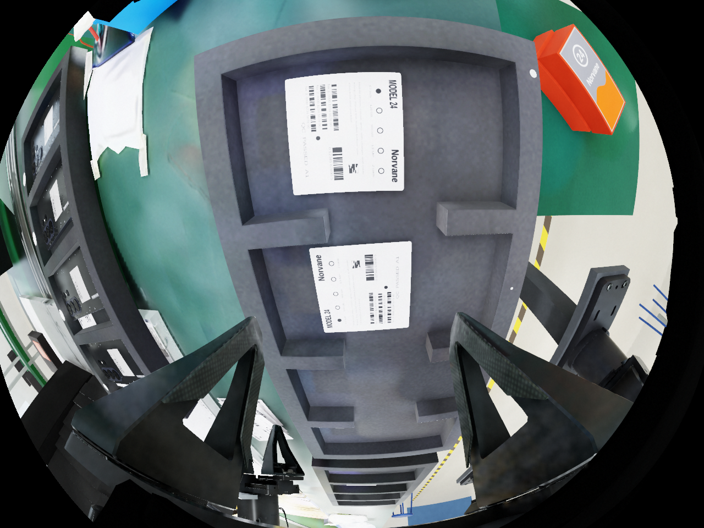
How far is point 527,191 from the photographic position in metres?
0.133

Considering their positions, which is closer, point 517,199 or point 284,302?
point 517,199

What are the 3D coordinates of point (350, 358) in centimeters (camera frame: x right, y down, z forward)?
(-0.2, 9.0, 22.8)

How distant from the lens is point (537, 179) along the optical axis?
0.423 feet

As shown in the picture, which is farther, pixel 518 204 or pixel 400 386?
pixel 400 386

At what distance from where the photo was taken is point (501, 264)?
166mm

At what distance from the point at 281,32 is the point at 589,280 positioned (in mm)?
341

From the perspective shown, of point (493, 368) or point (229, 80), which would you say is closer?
point (493, 368)

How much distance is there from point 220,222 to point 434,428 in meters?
0.368

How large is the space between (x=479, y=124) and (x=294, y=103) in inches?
4.76

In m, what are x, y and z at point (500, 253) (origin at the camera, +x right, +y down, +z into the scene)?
(0.111, -0.008, 0.166)

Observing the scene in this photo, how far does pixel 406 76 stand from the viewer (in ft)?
0.410

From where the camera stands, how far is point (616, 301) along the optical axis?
17.7 centimetres

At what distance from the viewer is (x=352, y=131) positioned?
5.53 inches

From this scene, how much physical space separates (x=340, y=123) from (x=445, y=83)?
7.4 centimetres

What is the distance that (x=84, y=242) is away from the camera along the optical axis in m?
0.147

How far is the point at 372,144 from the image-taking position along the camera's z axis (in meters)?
0.144
